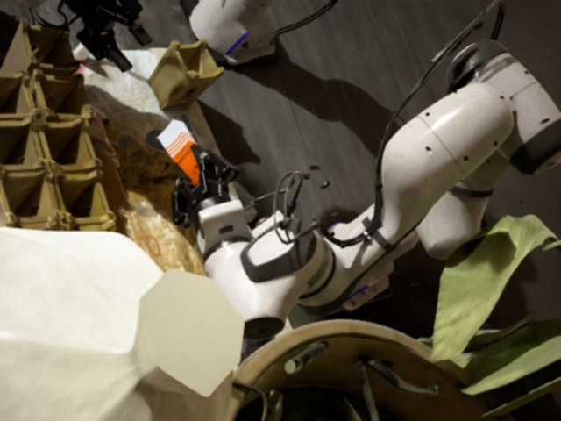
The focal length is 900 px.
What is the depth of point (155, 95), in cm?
182.8
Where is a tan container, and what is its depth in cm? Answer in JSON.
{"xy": [198, 72], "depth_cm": 182.3}
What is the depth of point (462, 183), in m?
1.52
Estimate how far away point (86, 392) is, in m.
0.62
